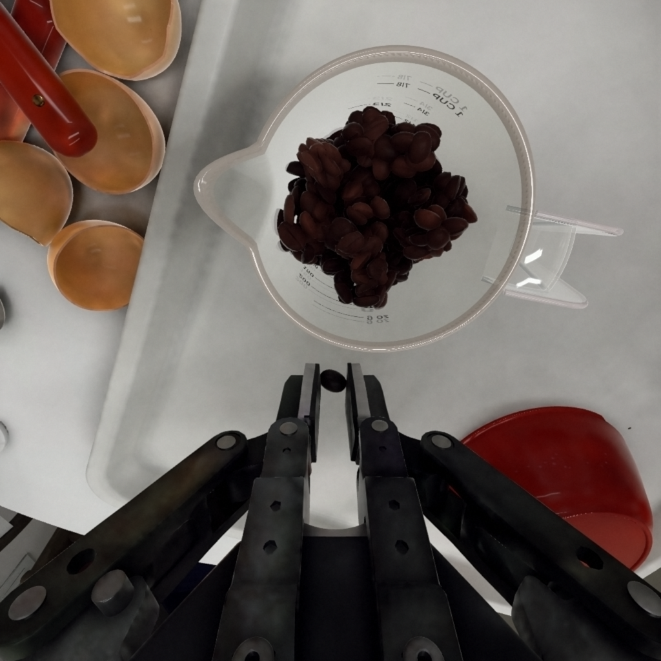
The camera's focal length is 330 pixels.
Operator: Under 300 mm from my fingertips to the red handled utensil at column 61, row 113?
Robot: Yep
